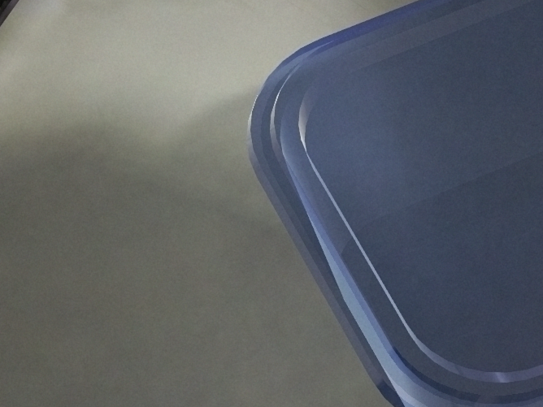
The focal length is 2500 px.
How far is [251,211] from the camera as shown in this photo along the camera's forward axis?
63.9cm

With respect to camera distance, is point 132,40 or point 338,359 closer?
point 338,359

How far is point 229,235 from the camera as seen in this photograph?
0.64 metres

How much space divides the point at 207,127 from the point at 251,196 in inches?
1.00

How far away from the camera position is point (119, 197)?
2.111 feet

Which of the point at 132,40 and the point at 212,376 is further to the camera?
the point at 132,40

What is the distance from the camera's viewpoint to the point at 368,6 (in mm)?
676

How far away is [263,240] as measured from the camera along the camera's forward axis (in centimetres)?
63.3

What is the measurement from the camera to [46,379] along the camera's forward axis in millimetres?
613

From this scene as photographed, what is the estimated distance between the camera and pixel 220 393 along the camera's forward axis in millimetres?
608

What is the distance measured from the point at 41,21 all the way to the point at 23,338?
0.334ft

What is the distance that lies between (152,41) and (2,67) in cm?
4.1

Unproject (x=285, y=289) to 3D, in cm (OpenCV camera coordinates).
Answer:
(0.4, 2.2, 62.4)

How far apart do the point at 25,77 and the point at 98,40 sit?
0.074 feet

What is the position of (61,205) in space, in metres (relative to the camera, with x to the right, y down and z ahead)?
(-0.054, 0.000, 0.643)

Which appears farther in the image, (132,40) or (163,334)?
(132,40)

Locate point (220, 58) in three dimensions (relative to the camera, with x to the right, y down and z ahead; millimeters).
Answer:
(-14, -39, 668)

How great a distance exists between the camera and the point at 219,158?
649mm

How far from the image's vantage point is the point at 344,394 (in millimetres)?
606

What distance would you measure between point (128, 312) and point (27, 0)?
0.352 ft
